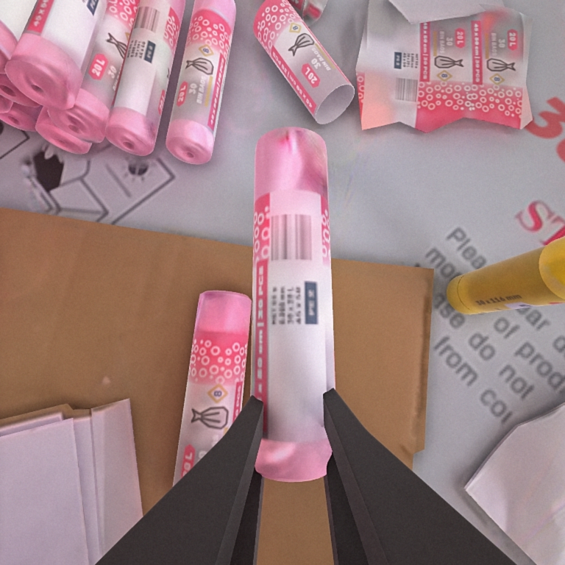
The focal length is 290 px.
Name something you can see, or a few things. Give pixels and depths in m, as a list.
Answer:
- yellow glue stick (527,285): 0.119 m
- printed sheet (404,79): 0.195 m
- labelled roll (279,321): 0.093 m

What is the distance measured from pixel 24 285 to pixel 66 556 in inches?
5.91

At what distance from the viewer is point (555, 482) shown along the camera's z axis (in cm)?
15.1

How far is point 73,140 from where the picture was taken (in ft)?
0.601

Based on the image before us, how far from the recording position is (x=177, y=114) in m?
0.176

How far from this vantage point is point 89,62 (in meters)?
0.167

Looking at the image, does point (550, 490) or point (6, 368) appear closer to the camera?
point (550, 490)

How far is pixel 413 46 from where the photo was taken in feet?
0.654

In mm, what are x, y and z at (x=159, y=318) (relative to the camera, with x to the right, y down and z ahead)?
(-74, 22, 174)

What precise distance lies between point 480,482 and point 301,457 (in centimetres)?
13.5

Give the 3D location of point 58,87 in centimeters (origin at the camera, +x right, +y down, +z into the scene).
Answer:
(-11.3, -9.8, 14.5)

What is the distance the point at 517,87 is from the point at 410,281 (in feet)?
0.503

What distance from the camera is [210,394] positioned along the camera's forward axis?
143 mm

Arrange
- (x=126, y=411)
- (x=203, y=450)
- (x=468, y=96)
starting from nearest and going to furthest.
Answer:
(x=203, y=450) → (x=126, y=411) → (x=468, y=96)

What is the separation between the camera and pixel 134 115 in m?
0.174

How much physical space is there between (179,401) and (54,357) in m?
0.079

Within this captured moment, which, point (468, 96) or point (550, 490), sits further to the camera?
point (468, 96)

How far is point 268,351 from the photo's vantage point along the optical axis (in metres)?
0.093
